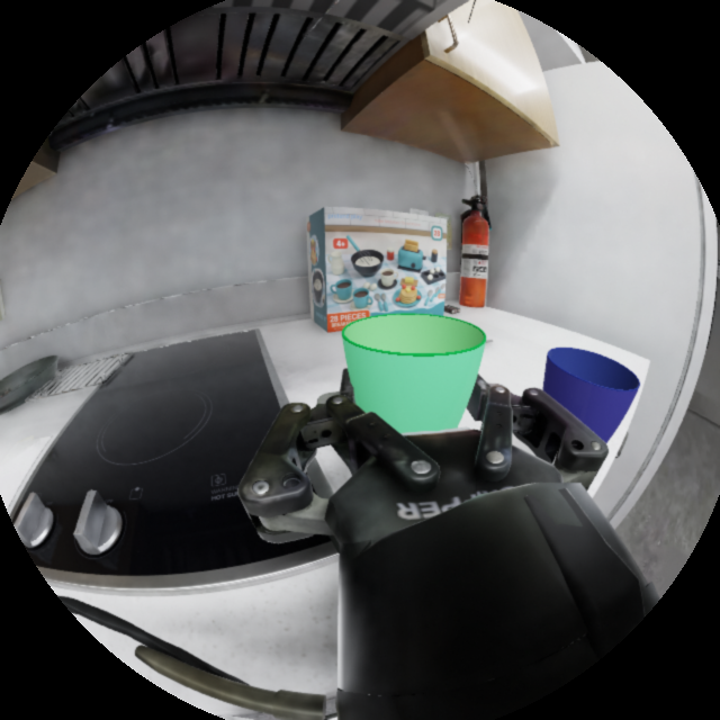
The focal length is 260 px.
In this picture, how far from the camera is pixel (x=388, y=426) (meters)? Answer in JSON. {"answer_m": 0.094}
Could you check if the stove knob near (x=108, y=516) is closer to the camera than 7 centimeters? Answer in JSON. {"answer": false}
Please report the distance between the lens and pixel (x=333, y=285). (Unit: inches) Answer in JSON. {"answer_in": 18.5}
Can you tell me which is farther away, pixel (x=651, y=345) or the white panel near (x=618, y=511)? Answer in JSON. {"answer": "white panel near (x=618, y=511)"}
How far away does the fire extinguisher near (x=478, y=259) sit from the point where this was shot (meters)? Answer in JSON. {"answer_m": 0.689}
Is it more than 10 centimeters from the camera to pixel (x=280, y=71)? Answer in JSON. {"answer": true}
